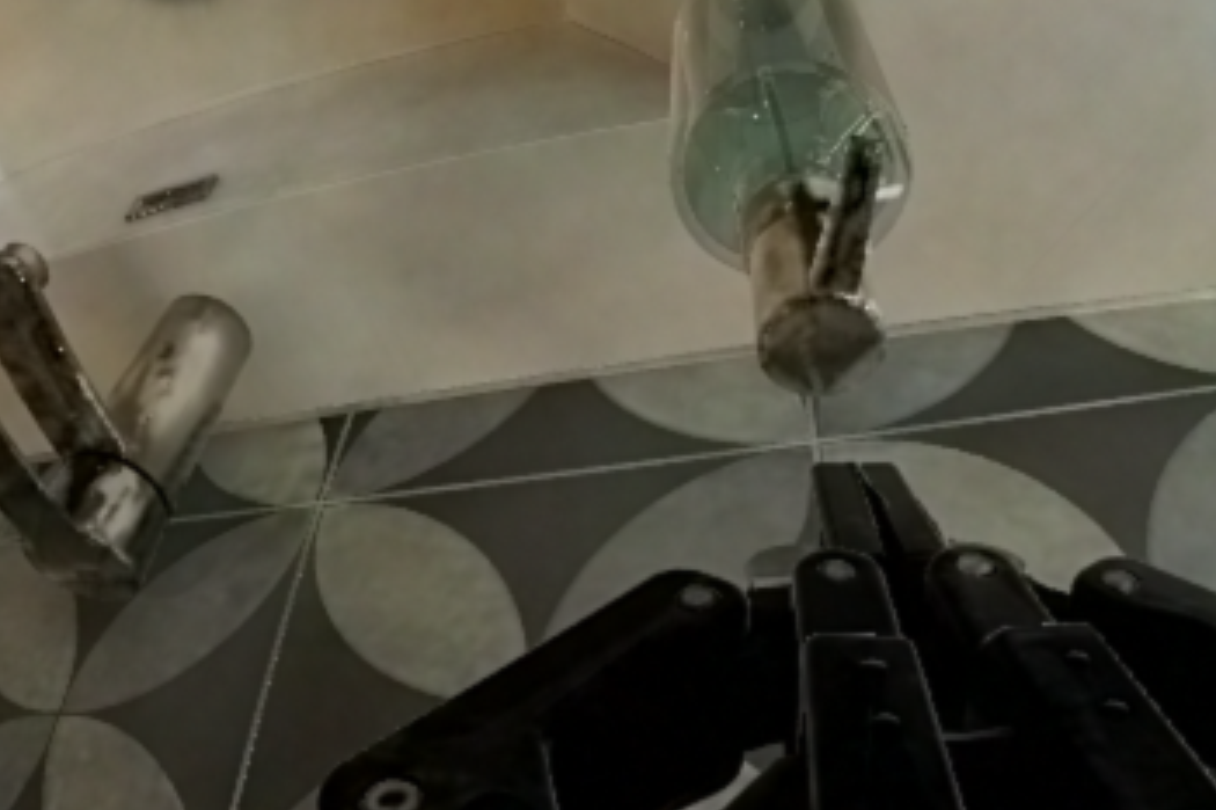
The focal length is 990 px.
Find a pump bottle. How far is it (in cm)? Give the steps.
Location: (734, 81)
Edge pixels: (671, 128), (888, 87)
Apparent size = √((888 − 671)² + (128 − 87)²) = 221 px
True size ≈ 6.1 cm
Distance = focal length × true size / apparent size = 990 × 6.1 / 221 = 27.3 cm
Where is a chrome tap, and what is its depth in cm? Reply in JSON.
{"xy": [178, 356], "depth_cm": 38.4}
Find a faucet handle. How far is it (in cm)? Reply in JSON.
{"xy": [67, 537], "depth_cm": 30.5}
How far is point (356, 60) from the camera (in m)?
0.47
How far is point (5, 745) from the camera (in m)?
0.34
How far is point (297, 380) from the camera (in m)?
0.46
